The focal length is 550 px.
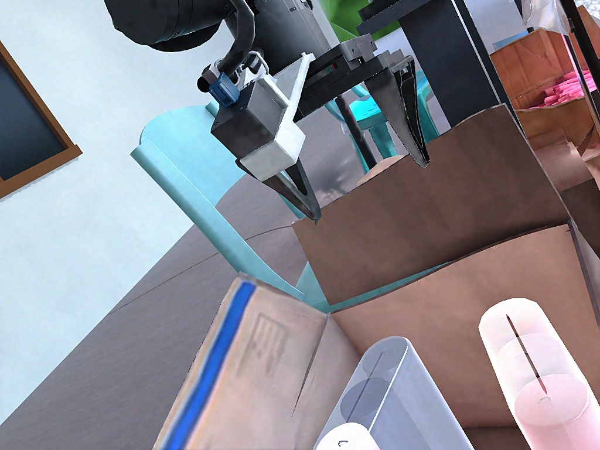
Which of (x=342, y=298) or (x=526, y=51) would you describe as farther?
(x=526, y=51)

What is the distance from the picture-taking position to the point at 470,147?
19.59 inches

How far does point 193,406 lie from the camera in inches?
16.27

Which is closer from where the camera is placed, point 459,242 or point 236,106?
point 236,106

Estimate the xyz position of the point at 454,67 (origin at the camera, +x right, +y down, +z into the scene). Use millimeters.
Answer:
(151, -154, 538)

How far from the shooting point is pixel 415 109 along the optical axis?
0.390m

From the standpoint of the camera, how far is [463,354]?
0.562 meters

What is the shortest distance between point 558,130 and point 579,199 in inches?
12.42

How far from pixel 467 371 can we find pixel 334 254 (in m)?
0.186

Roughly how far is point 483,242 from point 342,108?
1.260 metres

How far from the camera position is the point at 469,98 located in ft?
1.795

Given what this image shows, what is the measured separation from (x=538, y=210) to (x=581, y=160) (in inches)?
36.00

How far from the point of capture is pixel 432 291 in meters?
0.513

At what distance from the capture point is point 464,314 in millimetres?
526

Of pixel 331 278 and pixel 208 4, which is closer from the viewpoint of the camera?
pixel 208 4

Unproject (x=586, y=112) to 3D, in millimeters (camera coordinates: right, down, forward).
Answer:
(708, -277, 1364)

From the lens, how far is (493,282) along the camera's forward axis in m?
0.494
